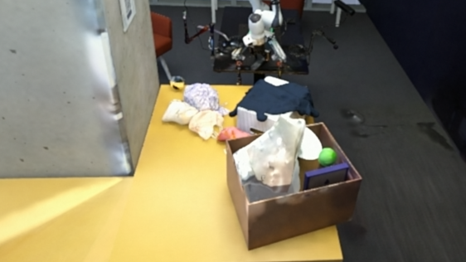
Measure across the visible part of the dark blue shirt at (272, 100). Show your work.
Physical size: about 41.3 cm
Opposite edges: (240, 100), (312, 100)
Size in pixels = 312 - 240 = 72 px
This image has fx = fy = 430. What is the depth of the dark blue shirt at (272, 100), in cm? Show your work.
Depth = focal length * physical size / size in pixels = 430 * 41.3 / 72 = 246.7 cm
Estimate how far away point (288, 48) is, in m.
2.93
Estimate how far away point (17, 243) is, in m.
1.66
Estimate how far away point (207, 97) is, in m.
2.39
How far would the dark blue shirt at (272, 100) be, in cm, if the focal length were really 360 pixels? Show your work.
Depth = focal length * physical size / size in pixels = 360 * 41.3 / 72 = 206.5 cm
